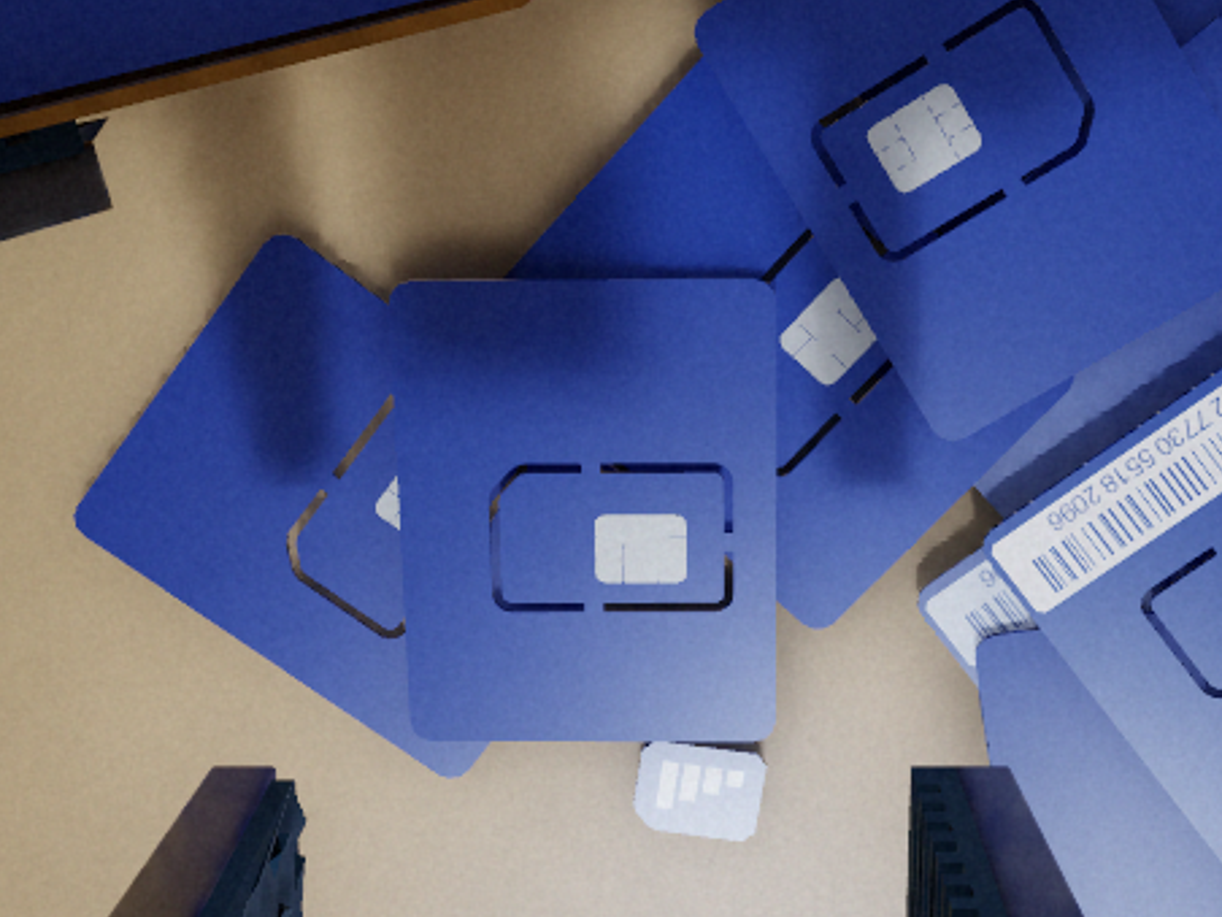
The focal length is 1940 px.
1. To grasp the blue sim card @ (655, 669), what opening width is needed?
0.04 m.
